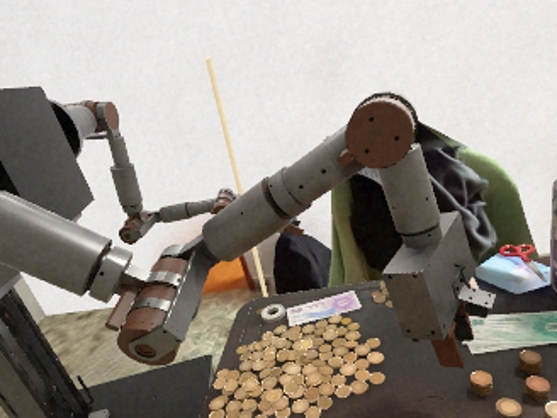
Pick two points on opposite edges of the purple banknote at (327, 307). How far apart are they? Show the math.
Actual size ≈ 14.5 cm
Edge pixels: (288, 318), (357, 299)
Apparent size = √((357 − 288)² + (318 − 299)²) = 72 px
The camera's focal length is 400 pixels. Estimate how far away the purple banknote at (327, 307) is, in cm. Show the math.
Depth = focal length × actual size / apparent size = 400 × 14.5 / 72 = 80.6 cm
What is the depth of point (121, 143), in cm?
120.5
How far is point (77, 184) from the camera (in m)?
0.929
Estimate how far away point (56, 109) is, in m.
0.964
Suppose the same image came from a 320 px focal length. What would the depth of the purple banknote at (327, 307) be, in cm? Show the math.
Depth = focal length × actual size / apparent size = 320 × 14.5 / 72 = 64.4 cm
